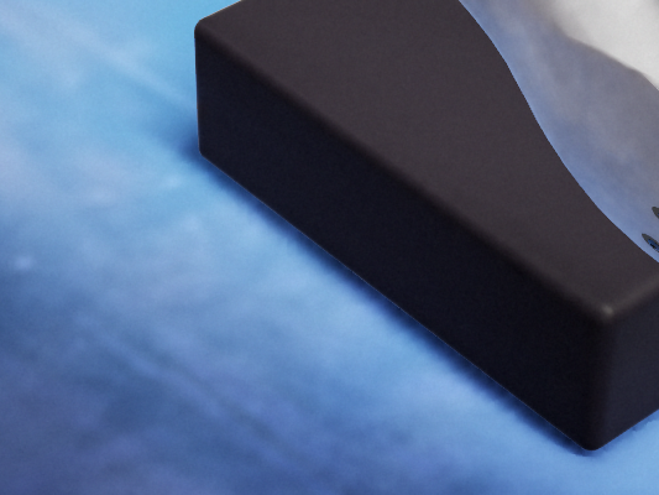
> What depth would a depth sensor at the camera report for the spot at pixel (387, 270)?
23.6 inches.
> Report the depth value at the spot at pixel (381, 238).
23.4 inches.
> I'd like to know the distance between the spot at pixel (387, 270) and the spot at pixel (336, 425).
1.8 inches.
